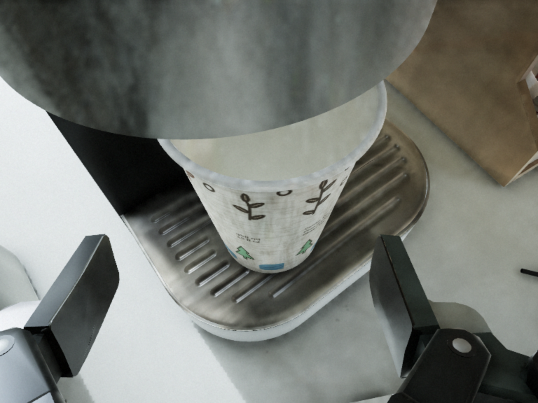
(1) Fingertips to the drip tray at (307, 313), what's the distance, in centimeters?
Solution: 11.4 cm, roughly.
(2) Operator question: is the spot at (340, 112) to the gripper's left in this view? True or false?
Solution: False.
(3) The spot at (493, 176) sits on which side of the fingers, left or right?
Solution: Right, as far as I can tell.
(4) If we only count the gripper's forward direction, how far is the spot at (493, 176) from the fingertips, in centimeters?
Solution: 15.8 cm along the approach axis.
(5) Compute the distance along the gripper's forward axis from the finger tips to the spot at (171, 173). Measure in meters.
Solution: About 0.111 m, forward only.
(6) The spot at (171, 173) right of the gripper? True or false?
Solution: False.
